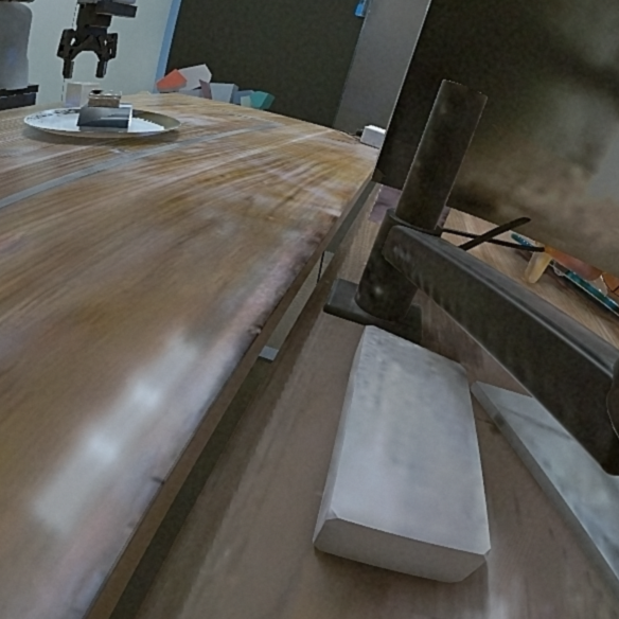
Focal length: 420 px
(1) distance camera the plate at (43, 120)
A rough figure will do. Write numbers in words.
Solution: Twenty-one inches.
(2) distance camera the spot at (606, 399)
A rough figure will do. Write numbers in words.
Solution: Four inches.
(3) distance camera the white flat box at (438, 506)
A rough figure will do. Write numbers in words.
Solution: Six inches.
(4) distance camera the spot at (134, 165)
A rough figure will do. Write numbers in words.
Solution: Seventeen inches.
